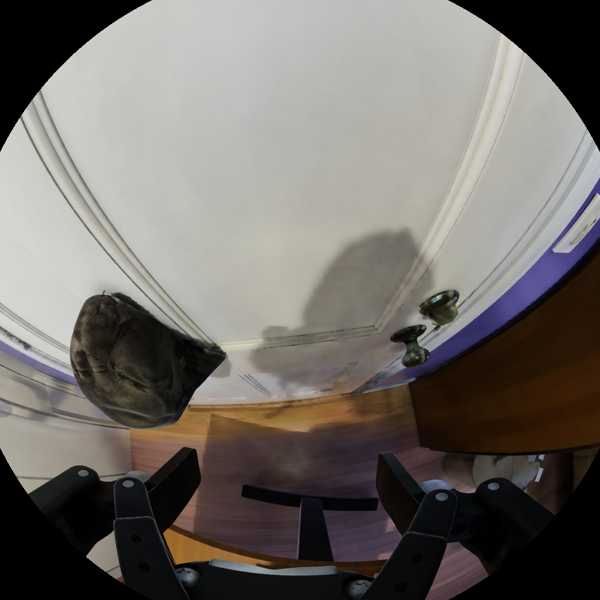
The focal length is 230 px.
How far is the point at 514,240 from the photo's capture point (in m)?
0.173

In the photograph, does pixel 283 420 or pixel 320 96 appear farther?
pixel 283 420

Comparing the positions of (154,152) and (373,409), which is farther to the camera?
(373,409)

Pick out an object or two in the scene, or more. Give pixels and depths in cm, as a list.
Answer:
- brown hat (110,361): 15.1 cm
- dimmer (555,250): 18.3 cm

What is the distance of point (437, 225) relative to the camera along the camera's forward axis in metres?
0.166

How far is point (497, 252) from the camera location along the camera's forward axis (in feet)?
0.630

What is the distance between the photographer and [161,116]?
0.248 ft

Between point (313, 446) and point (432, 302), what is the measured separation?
3.523ft

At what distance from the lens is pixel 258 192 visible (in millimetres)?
132

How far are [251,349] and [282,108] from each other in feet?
1.058

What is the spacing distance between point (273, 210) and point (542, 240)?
0.975 feet

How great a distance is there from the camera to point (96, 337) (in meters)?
0.141

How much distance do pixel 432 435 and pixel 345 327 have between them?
1.012 metres

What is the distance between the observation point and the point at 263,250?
180mm

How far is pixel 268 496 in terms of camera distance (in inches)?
31.48

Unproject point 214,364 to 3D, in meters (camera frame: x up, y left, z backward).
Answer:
(-0.100, 0.132, -0.331)

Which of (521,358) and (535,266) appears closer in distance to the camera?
(535,266)

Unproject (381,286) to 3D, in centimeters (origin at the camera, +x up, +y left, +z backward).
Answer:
(1.5, -9.2, -25.0)
